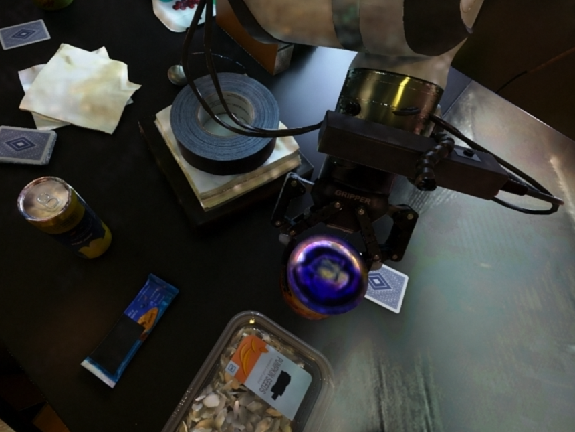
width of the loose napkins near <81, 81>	0.165 metres
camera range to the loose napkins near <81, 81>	0.574 metres
